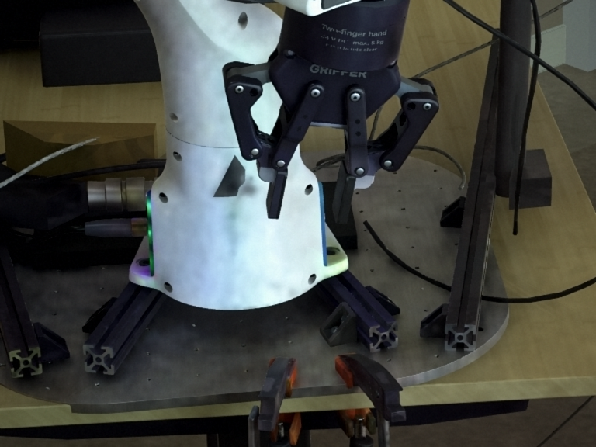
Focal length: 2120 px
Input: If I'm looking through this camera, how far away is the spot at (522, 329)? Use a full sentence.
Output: The range from the camera to the spot at (522, 329) is 1.80 m.
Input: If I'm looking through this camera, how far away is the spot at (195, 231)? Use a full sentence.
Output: The range from the camera to the spot at (195, 231) is 1.75 m.
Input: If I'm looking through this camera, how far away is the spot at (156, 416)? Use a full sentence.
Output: The range from the camera to the spot at (156, 416) is 1.72 m.
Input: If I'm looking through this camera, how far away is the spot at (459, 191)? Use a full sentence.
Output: The range from the camera to the spot at (459, 191) is 2.03 m.
